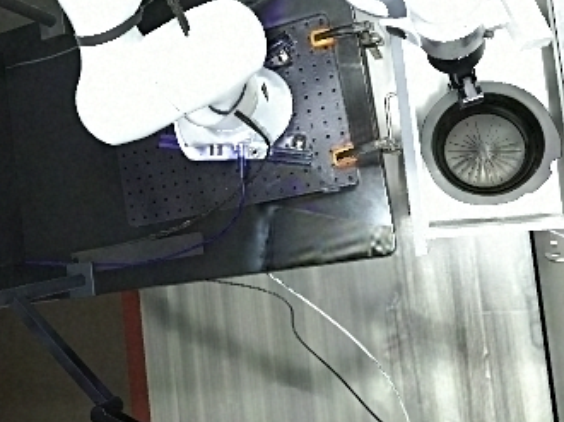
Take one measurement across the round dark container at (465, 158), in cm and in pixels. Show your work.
Real span ≈ 18.5 cm
Opposite edges: (491, 80), (491, 205)
Span in pixels = 205 − 80 = 125 px
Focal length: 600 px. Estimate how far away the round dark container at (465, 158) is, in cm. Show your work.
Depth = focal length × real span ÷ span in pixels = 600 × 18.5 ÷ 125 = 88.8 cm
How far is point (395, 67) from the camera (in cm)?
100.3
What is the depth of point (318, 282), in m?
1.825
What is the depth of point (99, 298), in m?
2.095
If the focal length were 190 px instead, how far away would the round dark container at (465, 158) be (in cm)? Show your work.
Depth = focal length × real span ÷ span in pixels = 190 × 18.5 ÷ 125 = 28.1 cm
